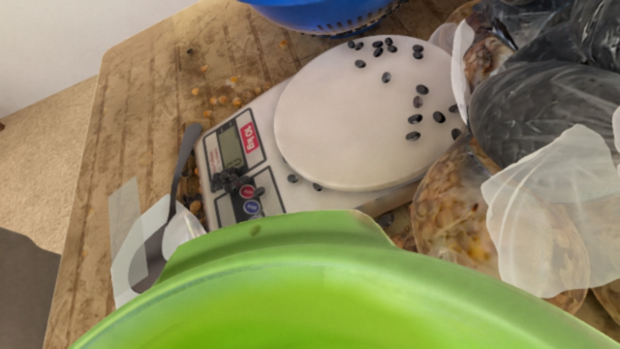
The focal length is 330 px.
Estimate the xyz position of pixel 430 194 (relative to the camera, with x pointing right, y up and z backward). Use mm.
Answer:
(66, -11, -179)

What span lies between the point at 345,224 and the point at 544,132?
10.3 centimetres

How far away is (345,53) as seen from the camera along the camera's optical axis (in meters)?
0.287

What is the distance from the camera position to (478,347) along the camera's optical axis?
103 millimetres

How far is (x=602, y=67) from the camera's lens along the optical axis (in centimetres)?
15.9

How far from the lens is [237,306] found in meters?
0.130

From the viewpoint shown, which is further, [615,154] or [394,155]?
[394,155]

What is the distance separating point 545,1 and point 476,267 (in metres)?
0.166

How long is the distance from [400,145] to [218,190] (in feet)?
0.504

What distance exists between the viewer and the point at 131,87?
437 millimetres

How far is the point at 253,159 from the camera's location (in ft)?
0.919

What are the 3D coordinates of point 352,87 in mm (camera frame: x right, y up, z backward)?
(34, 71, -265)

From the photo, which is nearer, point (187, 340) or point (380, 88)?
point (187, 340)

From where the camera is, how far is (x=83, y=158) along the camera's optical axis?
390 millimetres

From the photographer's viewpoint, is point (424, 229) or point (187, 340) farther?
point (424, 229)

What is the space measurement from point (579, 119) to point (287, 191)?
0.577ft

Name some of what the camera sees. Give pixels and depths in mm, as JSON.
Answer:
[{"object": "sheet", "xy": [129, 231], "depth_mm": 228}]

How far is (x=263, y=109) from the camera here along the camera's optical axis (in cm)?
30.4
